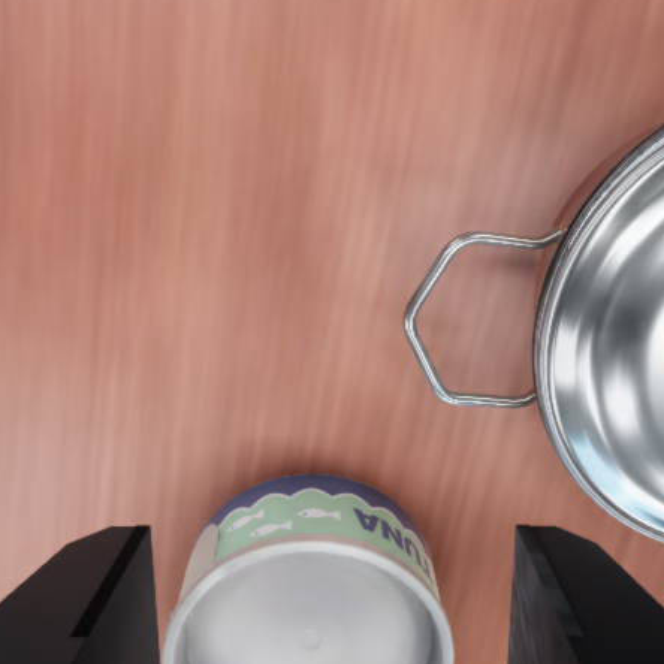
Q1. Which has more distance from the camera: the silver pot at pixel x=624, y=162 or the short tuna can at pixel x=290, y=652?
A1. Of the short tuna can at pixel x=290, y=652 and the silver pot at pixel x=624, y=162, the more remote from the camera is the short tuna can.

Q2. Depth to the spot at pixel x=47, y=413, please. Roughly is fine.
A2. Looking through the camera, the spot at pixel x=47, y=413 is about 0.19 m away.

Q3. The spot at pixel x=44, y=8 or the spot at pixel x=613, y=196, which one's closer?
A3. Comparing the spot at pixel x=613, y=196 with the spot at pixel x=44, y=8, the nearer to the camera is the spot at pixel x=613, y=196.

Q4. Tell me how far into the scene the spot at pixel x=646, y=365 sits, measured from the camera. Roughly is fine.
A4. In camera coordinates, the spot at pixel x=646, y=365 has a depth of 0.14 m.

